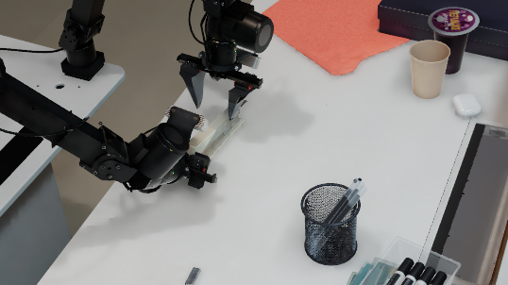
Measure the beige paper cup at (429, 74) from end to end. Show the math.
Physical span ≈ 11.2 cm
Endpoints: (429, 39), (429, 98)
Apparent span = 98 − 39 = 59 px
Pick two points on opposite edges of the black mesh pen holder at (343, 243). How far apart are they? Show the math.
Physical span ≈ 13.1 cm
Endpoints: (330, 183), (330, 266)
Apparent span = 266 − 183 = 83 px
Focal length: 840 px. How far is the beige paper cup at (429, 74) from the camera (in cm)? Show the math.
Distance from the camera = focal length × physical span / apparent span = 840 × 11.2 / 59 = 159.5 cm
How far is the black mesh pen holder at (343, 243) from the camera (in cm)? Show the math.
Distance from the camera = focal length × physical span / apparent span = 840 × 13.1 / 83 = 132.6 cm
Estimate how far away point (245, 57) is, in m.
1.549
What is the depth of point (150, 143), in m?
1.337
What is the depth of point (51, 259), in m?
2.014
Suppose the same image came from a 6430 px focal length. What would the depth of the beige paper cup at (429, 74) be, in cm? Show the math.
Distance from the camera = focal length × physical span / apparent span = 6430 × 11.2 / 59 = 1220.6 cm
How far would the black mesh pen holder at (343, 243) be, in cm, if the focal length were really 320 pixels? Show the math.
Distance from the camera = focal length × physical span / apparent span = 320 × 13.1 / 83 = 50.5 cm
